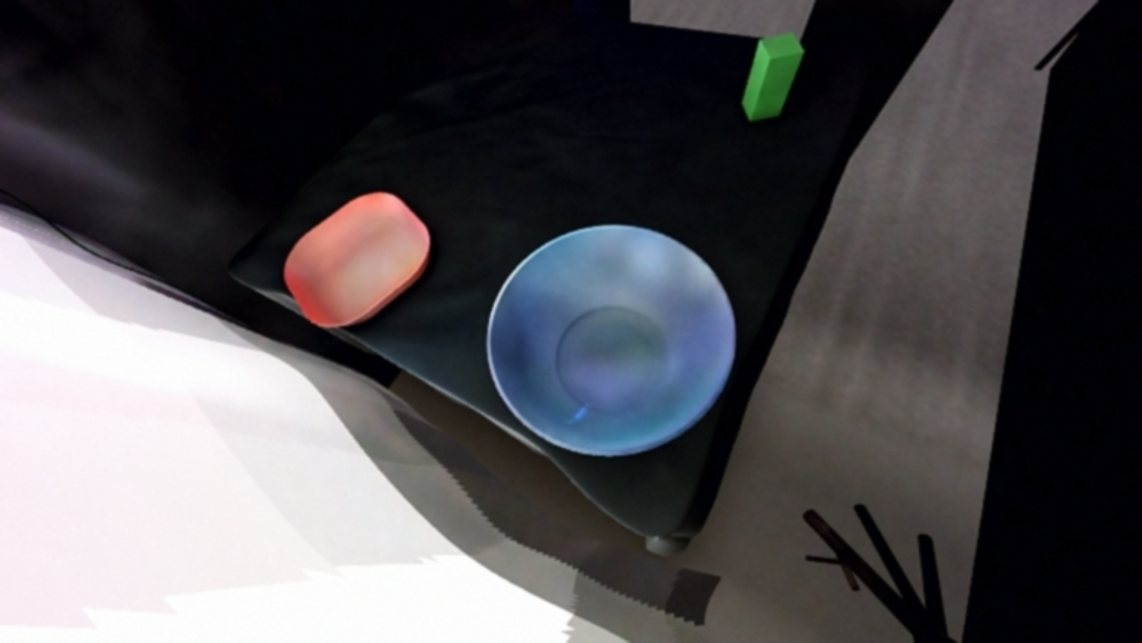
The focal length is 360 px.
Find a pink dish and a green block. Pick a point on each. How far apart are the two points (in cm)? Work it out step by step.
Pink dish: at (393, 238), depth ≈ 37.3 cm
Green block: at (769, 57), depth ≈ 31.0 cm
Offset in the image plane ≈ 38.0 cm
Depth offset = 37.3 - 31.0 = 6.3 cm
Distance = sqrt(offset in the image plane^2 + depth offset^2) = sqrt(38.0^2 + 6.3^2) = 38.5 cm
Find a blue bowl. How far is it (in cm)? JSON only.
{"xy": [610, 325], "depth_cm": 29.1}
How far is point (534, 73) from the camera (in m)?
0.452
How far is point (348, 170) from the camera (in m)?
0.433
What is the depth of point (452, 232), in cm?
36.7
